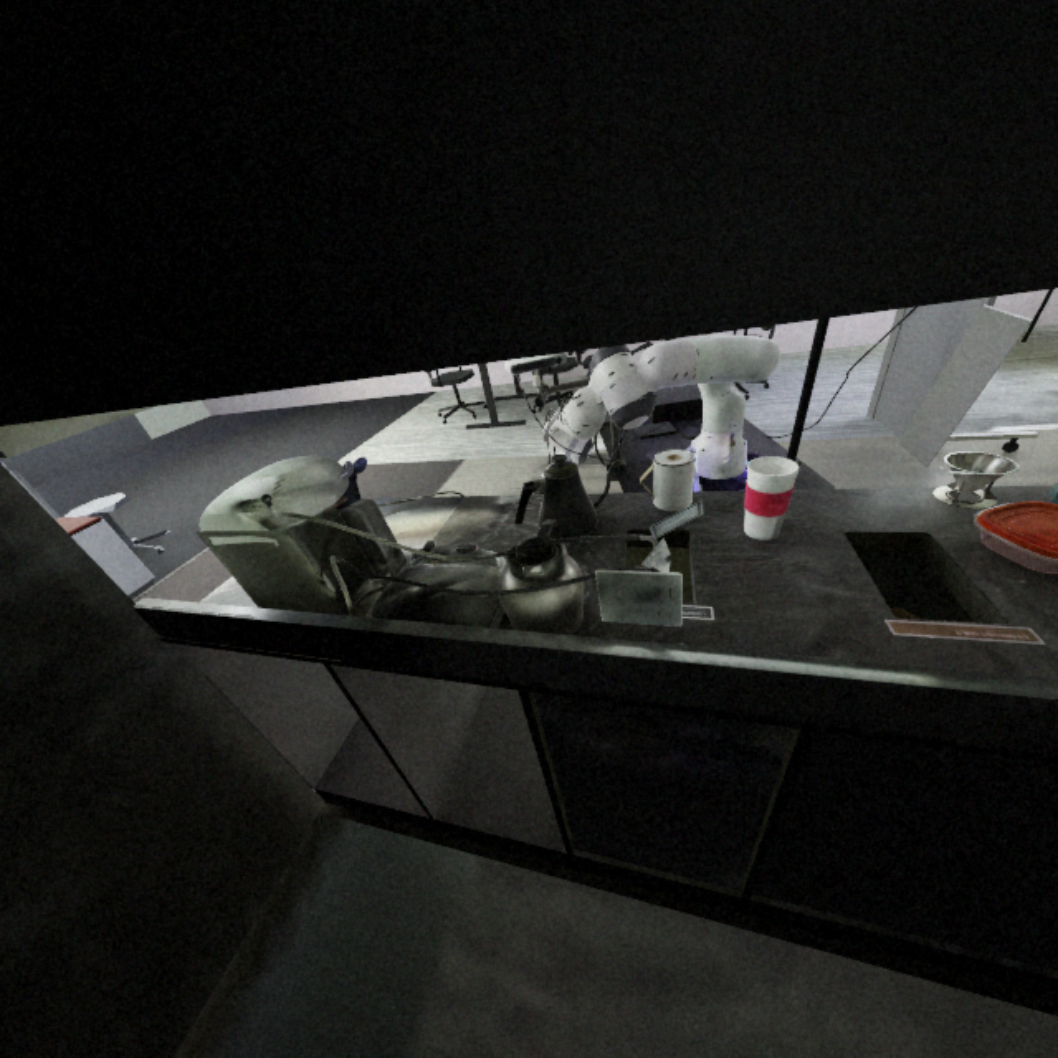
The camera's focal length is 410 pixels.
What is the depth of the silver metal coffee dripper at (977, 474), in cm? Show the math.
Physical size ≈ 12.6 cm
Edge pixels: (966, 508), (985, 453)
Size in pixels = sqrt((985 - 966)^2 + (508 - 453)^2) = 58 px
Depth = focal length * physical size / size in pixels = 410 * 12.6 / 58 = 89.1 cm
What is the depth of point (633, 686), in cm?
60.3
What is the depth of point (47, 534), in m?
0.769
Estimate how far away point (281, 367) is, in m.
0.439
